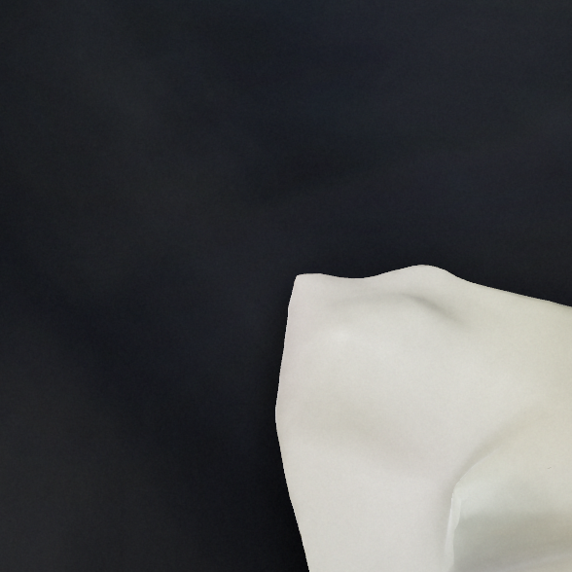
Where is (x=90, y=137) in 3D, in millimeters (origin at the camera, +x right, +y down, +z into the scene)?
(-28, -21, 319)

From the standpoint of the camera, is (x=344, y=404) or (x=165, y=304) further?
(x=165, y=304)

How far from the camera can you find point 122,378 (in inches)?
12.81

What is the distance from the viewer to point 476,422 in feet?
1.01

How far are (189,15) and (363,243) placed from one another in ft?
0.17

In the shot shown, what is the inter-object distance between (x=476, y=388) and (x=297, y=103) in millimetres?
50

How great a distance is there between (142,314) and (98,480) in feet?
0.10

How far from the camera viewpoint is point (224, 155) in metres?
0.33

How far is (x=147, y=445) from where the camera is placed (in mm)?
327

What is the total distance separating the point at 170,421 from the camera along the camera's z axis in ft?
1.10

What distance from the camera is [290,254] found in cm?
34.3

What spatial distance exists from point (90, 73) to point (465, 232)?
0.210 feet

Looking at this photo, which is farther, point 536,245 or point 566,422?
point 536,245

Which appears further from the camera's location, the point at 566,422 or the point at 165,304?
the point at 165,304

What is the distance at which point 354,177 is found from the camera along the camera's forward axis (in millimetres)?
332

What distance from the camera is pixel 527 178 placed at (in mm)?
327

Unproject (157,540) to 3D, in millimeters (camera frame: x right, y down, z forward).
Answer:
(-19, 37, 324)

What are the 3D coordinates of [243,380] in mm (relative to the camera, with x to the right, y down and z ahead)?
(-7, 15, 349)

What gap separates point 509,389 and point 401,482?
2.0cm

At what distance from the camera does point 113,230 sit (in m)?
0.33

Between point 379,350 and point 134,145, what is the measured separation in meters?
0.05
